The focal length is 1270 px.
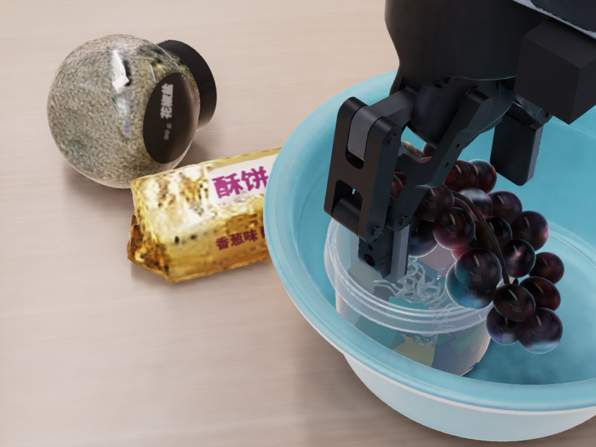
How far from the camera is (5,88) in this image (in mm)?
784

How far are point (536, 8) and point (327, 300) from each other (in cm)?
23.7

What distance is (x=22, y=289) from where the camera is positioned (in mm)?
671

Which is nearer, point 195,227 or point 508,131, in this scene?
point 508,131

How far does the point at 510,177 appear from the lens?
0.621 m

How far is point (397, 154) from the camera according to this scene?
506mm

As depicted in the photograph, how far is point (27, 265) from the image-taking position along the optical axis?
2.240ft

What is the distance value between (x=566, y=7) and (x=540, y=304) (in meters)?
0.190

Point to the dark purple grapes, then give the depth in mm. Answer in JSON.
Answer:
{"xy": [467, 208], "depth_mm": 595}

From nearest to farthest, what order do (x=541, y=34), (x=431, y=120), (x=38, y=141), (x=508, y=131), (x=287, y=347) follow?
(x=541, y=34), (x=431, y=120), (x=508, y=131), (x=287, y=347), (x=38, y=141)

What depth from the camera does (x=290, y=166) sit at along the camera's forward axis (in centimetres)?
61.5

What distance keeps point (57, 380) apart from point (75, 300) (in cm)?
5.2

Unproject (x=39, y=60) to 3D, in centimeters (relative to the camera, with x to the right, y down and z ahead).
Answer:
(-16.3, -10.3, 80.3)

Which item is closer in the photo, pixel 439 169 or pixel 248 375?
pixel 439 169

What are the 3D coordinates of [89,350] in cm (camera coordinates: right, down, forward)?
(-10.6, 6.4, 64.3)

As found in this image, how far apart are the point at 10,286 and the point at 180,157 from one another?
0.115m

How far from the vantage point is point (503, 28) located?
47.5cm

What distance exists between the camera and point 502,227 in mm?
584
